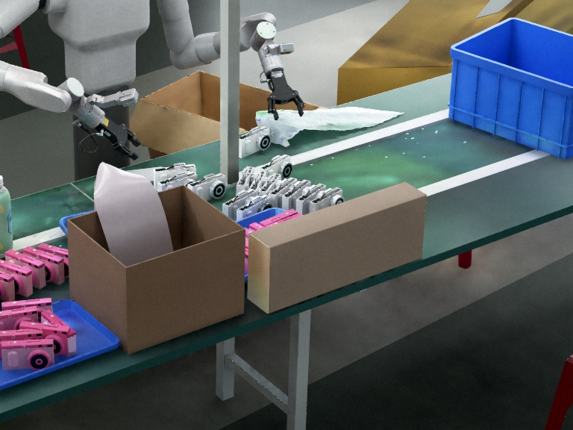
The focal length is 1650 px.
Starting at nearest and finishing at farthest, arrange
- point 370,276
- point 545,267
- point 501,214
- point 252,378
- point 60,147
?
1. point 370,276
2. point 501,214
3. point 252,378
4. point 545,267
5. point 60,147

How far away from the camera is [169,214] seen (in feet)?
13.462

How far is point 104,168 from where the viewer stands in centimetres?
412.5

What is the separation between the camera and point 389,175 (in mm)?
4715

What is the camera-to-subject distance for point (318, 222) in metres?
4.044

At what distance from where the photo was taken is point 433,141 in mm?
4914

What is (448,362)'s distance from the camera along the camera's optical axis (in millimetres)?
5180

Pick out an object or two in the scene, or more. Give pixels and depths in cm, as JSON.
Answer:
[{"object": "cardboard carton", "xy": [161, 310], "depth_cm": 385.2}]

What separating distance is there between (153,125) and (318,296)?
1295 millimetres

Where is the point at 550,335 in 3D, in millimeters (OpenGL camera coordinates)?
(855, -390, -5334)

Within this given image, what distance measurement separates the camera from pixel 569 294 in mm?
5567

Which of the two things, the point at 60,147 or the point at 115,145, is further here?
the point at 60,147

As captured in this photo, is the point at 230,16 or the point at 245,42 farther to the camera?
the point at 245,42

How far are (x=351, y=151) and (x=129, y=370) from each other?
1287 mm

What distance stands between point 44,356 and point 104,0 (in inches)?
50.58

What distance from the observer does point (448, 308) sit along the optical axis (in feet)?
17.934

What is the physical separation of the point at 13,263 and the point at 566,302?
7.022 ft

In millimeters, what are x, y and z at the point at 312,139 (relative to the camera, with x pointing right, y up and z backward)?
(76, 224, -4880)
